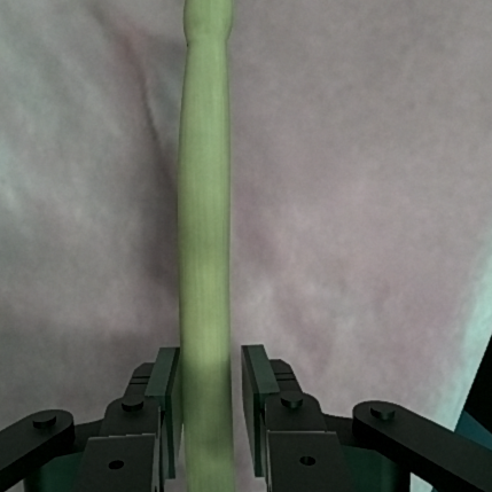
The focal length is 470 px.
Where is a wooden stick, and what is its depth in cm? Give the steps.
Position in the image: (194, 209)
Opposite edges: (177, 237), (230, 237)
Apparent span = 230 - 177 = 53 px
Actual span ~ 1.5 cm
Depth = focal length * actual span / apparent span = 470 * 1.5 / 53 = 13.3 cm
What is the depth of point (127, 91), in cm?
16.9
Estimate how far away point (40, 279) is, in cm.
18.3
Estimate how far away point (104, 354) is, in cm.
18.7
